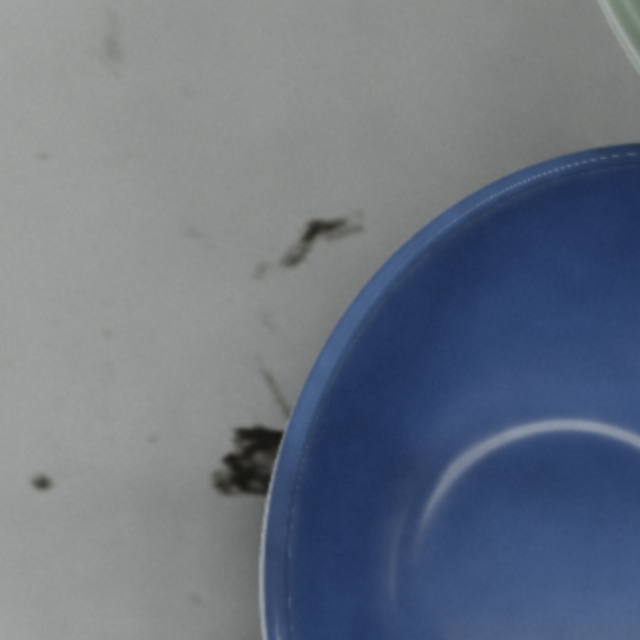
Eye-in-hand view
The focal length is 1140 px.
how far is it the point at (426, 633) to the point at (209, 605)
Use mm. They're about 40 millimetres apart.
Estimate the true distance between the point at (515, 426) and the point at (552, 360). Use mm. Straight line: 14 millimetres.
i need the depth for the point at (552, 360)
Use mm. The depth is 216 millimetres.
How far does the camera sit from the point at (171, 534)? Use mm. 205 millimetres or so.
What depth would a depth sensor at the camera report for the point at (515, 426)? Use mm. Roughly 216 millimetres from the viewpoint.
At what distance from the camera does the point at (426, 633) appear? Use mm. Close to 203 millimetres.
Distance from camera to the point at (209, 605): does it exceed 400 millimetres? (Y/N) N
how far is the point at (171, 534) from the point at (169, 236) in real life
Use mm. Looks like 57 millimetres.
